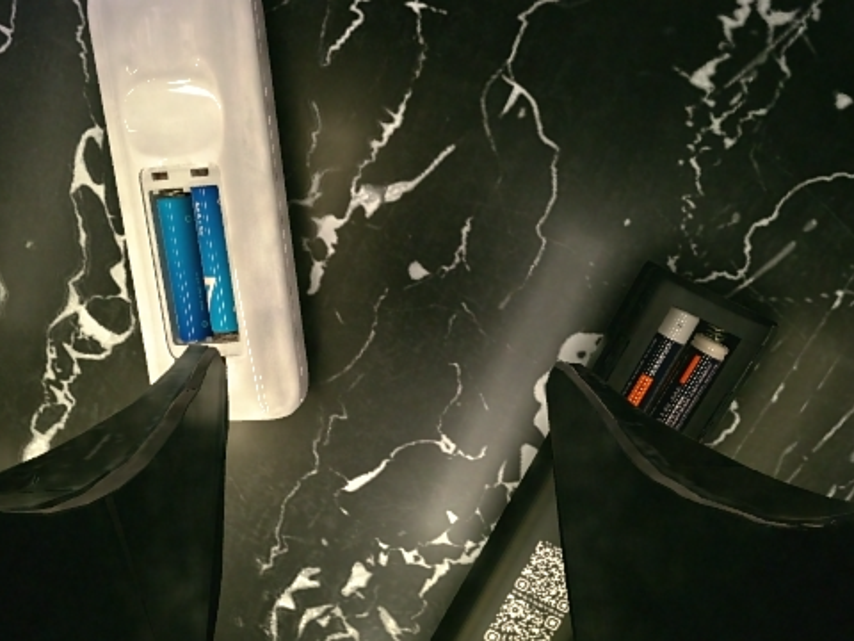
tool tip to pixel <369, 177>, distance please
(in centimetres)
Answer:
7.9cm
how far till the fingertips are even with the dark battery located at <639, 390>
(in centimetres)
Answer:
1.9cm
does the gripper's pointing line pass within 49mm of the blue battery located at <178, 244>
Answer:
no
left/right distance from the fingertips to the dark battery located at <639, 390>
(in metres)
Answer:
0.070m right
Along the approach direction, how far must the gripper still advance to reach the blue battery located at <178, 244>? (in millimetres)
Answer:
53mm
